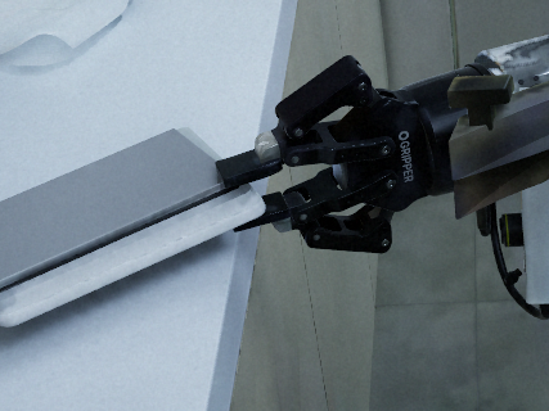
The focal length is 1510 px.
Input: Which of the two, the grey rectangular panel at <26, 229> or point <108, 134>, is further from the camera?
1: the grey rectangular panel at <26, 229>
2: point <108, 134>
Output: 2
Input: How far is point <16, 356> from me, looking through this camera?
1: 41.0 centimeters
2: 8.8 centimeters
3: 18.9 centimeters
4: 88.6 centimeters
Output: 4
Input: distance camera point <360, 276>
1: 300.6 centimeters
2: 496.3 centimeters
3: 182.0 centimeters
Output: 3
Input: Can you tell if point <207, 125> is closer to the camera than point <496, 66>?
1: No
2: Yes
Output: 1
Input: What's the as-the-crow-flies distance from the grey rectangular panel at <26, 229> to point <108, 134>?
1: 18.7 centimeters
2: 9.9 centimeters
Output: 1
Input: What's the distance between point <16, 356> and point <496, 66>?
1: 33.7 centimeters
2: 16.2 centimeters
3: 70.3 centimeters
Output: 1
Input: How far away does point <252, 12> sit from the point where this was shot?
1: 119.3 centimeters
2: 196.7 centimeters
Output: 1
